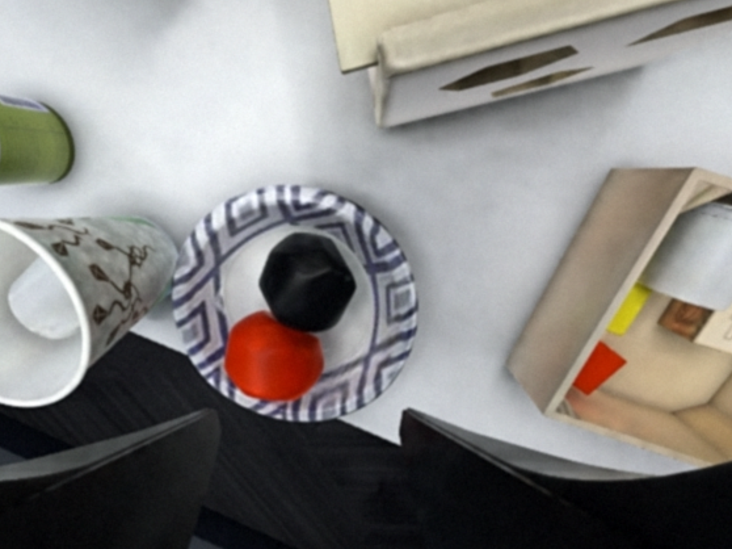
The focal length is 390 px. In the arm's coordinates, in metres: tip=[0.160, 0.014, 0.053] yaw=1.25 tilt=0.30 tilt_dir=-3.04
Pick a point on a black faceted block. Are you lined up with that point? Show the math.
Black faceted block: pixel (312, 290)
Where the gripper would land: (338, 305)
Gap right in the image ≈ -0.013 m
Gap up in the image ≈ 0.010 m
Image right, in the arm's axes = (cos(yaw), sin(yaw)) = (cos(1.25), sin(1.25)) = (0.315, 0.949)
Image up, in the arm's axes = (-sin(yaw), cos(yaw)) = (-0.949, 0.315)
Move = gap right × image right + gap up × image up = -0.013 × (0.315, 0.949) + 0.010 × (-0.949, 0.315) = (-0.014, -0.009) m
New position = tip + move = (0.160, 0.014) + (-0.014, -0.009) = (0.146, 0.005) m
Length of the move = √((-0.014)² + (-0.009)²) = 0.017 m
Lined up (within 0.02 m)? 0.017 < 0.02, so yes
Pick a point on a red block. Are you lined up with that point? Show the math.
Red block: pixel (268, 376)
Where the gripper would land: (338, 305)
Gap right in the image ≈ -0.036 m
Gap up in the image ≈ -0.036 m
Image right, in the arm's axes = (cos(yaw), sin(yaw)) = (cos(1.25), sin(1.25)) = (0.315, 0.949)
Image up, in the arm's axes = (-sin(yaw), cos(yaw)) = (-0.949, 0.315)
Move = gap right × image right + gap up × image up = -0.036 × (0.315, 0.949) + (-0.036) × (-0.949, 0.315) = (0.023, -0.046) m
New position = tip + move = (0.160, 0.014) + (0.023, -0.046) = (0.183, -0.032) m
Length of the move = √(0.023² + (-0.046)²) = 0.051 m
Lined up (within 0.02 m)? 0.051 ≥ 0.02, so no
